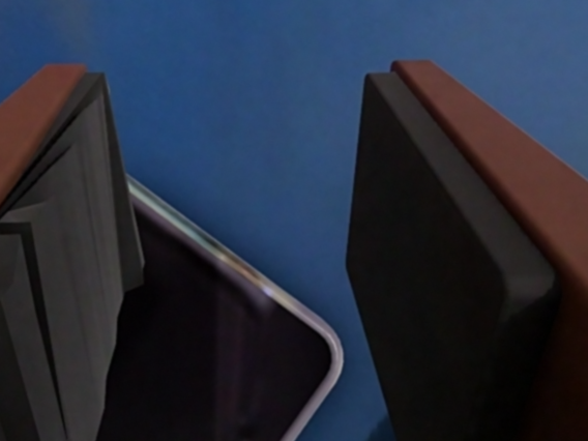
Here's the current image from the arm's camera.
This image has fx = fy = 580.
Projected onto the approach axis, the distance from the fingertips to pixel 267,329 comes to 3.4 centimeters.
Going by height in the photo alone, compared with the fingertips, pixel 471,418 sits lower.
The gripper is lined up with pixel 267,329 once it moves 0.6 centimeters right and 5.5 centimeters down.
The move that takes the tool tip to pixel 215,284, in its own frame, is 0.5 centimeters left, 4.7 centimeters down and 4.0 centimeters forward.
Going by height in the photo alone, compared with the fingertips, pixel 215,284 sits lower.
